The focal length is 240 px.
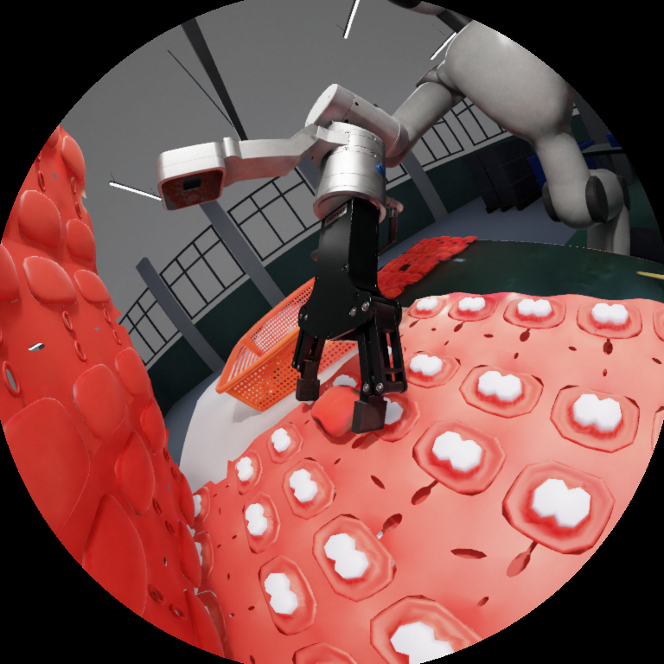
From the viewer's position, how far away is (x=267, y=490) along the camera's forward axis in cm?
13.4

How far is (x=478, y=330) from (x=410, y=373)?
59 millimetres

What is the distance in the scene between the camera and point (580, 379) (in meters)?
0.068

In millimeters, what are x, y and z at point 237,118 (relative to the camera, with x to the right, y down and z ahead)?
(-463, -1047, 754)

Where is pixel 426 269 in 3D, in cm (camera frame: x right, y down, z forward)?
(22.8, -15.1, 52.5)

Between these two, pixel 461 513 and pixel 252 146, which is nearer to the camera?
pixel 461 513

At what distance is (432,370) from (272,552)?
0.481 ft

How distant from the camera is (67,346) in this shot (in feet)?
0.203

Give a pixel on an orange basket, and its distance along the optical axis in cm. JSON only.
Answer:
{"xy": [221, 389], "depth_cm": 33.3}

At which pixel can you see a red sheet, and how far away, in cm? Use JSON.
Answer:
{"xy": [388, 274], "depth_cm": 68.4}

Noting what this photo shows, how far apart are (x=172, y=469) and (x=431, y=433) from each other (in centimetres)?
18.4

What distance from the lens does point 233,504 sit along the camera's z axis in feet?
0.444

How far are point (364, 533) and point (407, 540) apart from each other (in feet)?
0.074

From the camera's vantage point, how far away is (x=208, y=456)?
1.175 ft

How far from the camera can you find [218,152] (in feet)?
0.327

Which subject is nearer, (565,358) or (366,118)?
(565,358)

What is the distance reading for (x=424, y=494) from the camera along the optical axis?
91 millimetres

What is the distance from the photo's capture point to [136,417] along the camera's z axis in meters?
0.107
